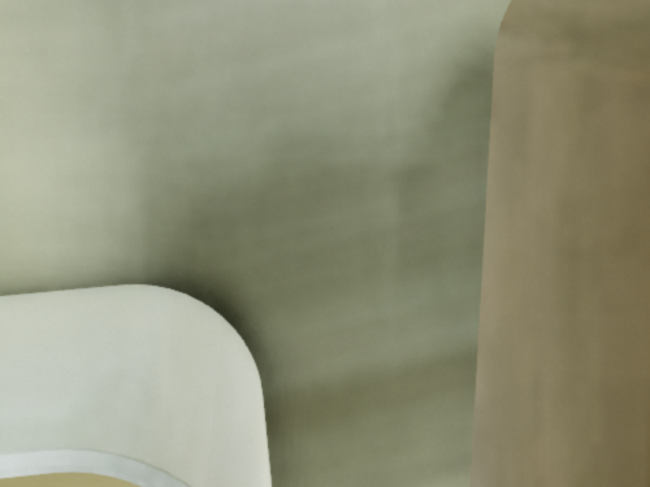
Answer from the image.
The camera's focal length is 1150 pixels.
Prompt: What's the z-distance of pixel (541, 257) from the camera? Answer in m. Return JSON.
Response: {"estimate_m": 0.118}

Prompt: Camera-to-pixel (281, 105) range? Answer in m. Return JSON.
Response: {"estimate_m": 0.222}

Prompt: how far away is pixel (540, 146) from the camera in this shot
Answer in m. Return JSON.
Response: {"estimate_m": 0.119}

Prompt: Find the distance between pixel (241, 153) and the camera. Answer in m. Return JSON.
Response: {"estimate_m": 0.224}

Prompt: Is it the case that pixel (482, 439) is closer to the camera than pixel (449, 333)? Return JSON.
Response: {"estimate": true}

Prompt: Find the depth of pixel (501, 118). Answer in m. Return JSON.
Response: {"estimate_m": 0.138}

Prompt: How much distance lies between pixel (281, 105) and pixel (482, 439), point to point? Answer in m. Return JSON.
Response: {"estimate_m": 0.096}

